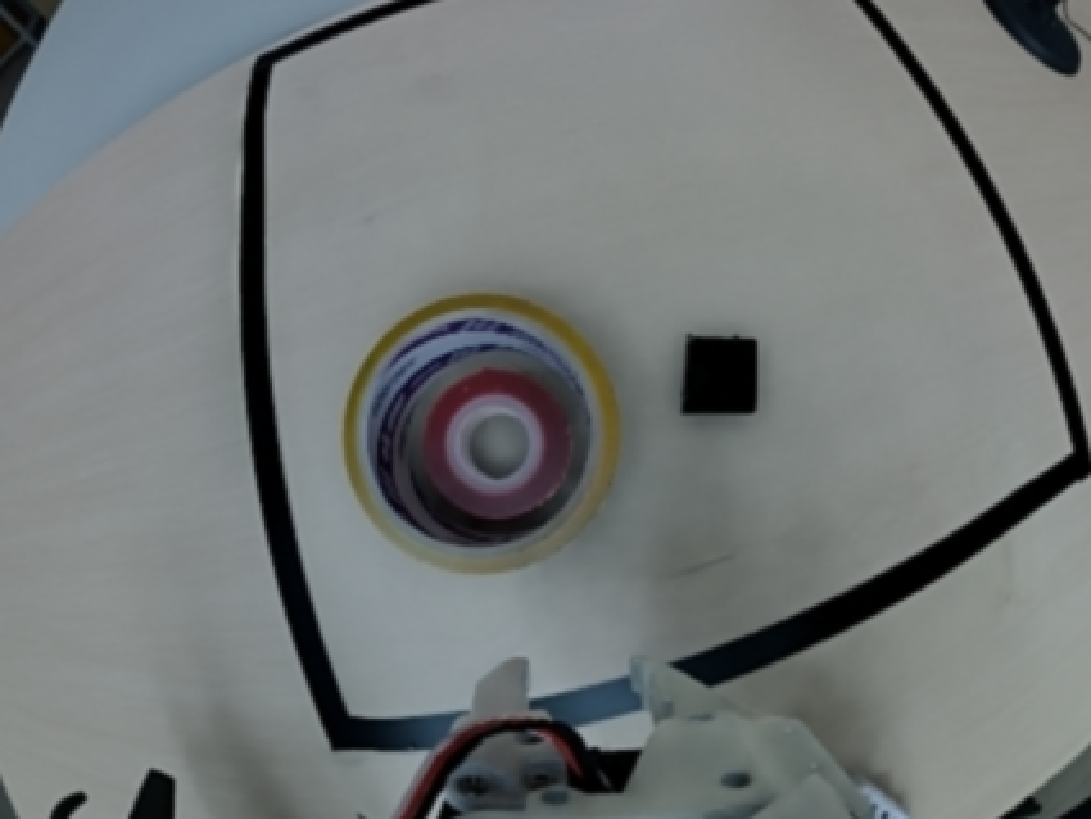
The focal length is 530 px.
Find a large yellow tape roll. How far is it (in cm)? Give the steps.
Location: (370, 406)
Edges: (381, 533), (579, 335)
Size in pixels = √((579 − 381)² + (533 − 335)²) = 280 px
True size ≈ 9.5 cm
Depth = focal length × true size ÷ size in pixels = 530 × 9.5 ÷ 280 = 18.0 cm
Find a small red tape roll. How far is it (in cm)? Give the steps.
Location: (553, 453)
Edges: (462, 377), (529, 510)
Size in pixels = √((529 − 462)² + (510 − 377)²) = 149 px
True size ≈ 5.6 cm
Depth = focal length × true size ÷ size in pixels = 530 × 5.6 ÷ 149 = 19.9 cm
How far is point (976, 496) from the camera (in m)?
0.192
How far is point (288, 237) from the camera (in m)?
0.240
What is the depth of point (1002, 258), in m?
0.219
